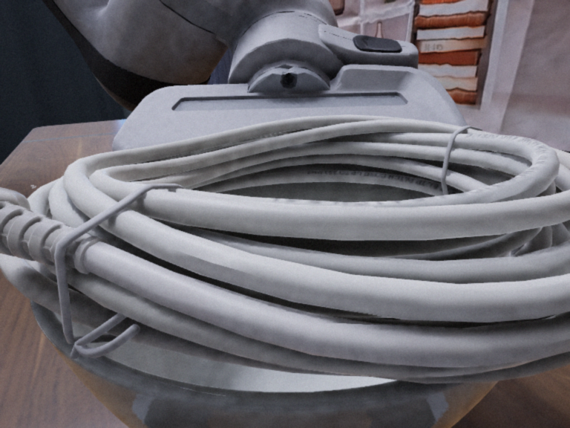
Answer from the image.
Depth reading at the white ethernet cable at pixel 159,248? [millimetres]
56 mm
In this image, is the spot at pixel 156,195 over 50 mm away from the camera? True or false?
true
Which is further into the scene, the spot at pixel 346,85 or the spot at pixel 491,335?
the spot at pixel 346,85
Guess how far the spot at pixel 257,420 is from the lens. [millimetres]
62 mm
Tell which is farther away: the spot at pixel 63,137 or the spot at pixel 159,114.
the spot at pixel 63,137
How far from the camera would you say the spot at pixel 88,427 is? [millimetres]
173 mm
